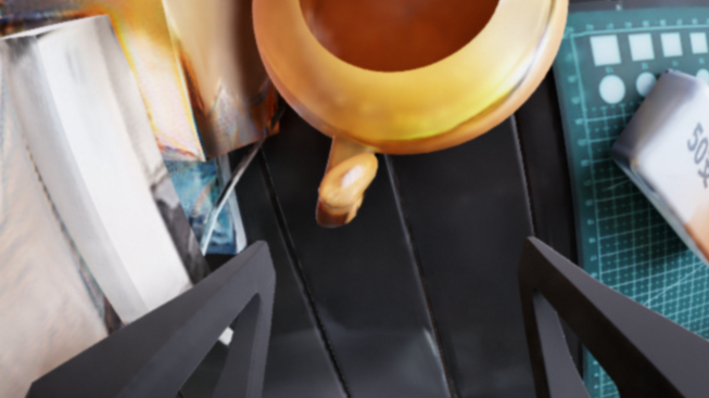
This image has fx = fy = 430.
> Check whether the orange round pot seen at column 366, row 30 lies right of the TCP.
No.
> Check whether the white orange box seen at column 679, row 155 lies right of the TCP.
Yes.
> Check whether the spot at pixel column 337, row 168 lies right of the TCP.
No.
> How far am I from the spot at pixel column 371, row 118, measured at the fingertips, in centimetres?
3.9 centimetres.
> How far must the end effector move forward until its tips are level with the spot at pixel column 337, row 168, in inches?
0.8 inches.
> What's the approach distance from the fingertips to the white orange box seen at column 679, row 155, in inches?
1.8 inches.
